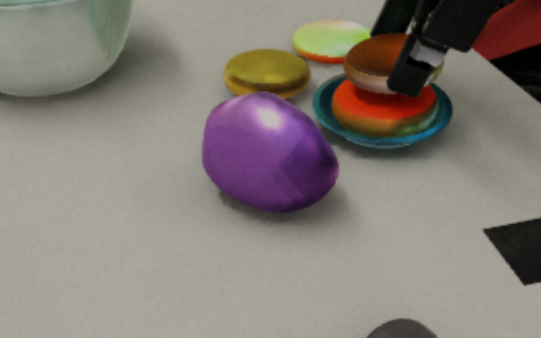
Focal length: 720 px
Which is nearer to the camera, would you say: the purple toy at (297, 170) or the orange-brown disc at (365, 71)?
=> The purple toy
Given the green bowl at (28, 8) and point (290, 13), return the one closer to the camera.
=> The green bowl at (28, 8)
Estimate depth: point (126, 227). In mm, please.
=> 405 millimetres
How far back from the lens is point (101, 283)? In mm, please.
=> 367 millimetres
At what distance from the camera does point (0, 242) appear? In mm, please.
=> 393 millimetres
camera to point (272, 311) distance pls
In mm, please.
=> 353 millimetres
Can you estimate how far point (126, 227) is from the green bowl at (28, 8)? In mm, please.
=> 163 millimetres
